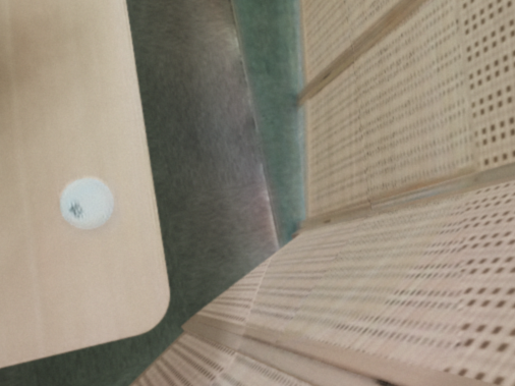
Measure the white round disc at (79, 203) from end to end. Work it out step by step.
Physical size ≈ 7.3 cm
Edge pixels: (60, 203), (113, 203)
Apparent size = 113 - 60 = 53 px
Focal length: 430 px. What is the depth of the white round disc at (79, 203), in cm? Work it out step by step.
Distance = focal length · physical size / apparent size = 430 · 7.3 / 53 = 59.2 cm
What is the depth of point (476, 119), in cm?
83.7
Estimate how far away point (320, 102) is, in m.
1.45
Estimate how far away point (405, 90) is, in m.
1.05
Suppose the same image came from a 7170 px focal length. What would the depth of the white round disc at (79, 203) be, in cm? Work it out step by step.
Distance = focal length · physical size / apparent size = 7170 · 7.3 / 53 = 987.6 cm
